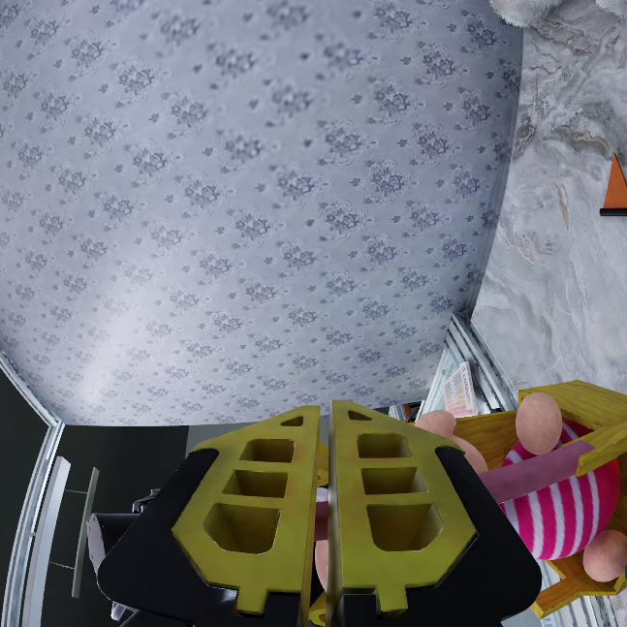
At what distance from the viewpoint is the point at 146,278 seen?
495mm

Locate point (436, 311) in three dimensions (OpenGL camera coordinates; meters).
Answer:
(0.232, 0.004, -0.610)

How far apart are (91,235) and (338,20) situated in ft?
1.498

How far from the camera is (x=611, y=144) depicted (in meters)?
0.204

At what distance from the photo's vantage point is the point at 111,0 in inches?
9.17

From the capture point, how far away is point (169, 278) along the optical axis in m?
0.501

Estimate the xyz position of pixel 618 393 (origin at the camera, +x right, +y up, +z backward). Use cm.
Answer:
(17.5, -4.5, -13.4)

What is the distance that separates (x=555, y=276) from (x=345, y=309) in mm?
346

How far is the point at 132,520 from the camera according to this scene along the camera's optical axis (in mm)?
193

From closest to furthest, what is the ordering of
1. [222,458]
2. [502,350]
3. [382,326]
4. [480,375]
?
1. [222,458]
2. [502,350]
3. [480,375]
4. [382,326]

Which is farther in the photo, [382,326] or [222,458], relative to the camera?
[382,326]

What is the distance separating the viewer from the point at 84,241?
436 mm

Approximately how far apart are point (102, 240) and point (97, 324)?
0.178m

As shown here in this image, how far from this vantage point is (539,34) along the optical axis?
236mm

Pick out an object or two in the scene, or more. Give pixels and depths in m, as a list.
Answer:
- flag (620, 206): 0.209 m
- teddy bear (517, 8): 0.199 m

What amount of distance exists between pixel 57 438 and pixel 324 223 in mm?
860

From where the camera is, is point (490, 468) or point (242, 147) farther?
point (242, 147)

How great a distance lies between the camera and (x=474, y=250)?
1.745ft
